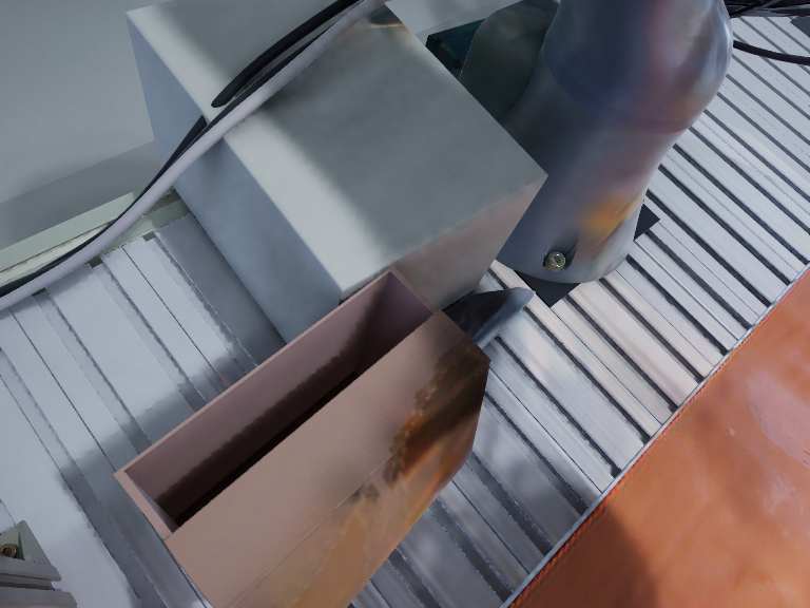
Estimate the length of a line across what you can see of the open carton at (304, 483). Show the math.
Physical size ≈ 17.1 cm
Endpoints: (185, 573), (483, 351)
Size in pixels = sqrt((483 - 185)^2 + (573 - 351)^2) = 372 px
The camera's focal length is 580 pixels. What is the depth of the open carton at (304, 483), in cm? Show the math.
Distance from the camera = focal length * physical size / size in pixels = 580 * 17.1 / 372 = 26.7 cm
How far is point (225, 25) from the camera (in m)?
0.382
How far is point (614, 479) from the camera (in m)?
0.462
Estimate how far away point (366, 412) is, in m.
0.280
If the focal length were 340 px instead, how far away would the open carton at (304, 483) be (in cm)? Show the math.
Distance from the camera = focal length * physical size / size in pixels = 340 * 17.1 / 372 = 15.6 cm
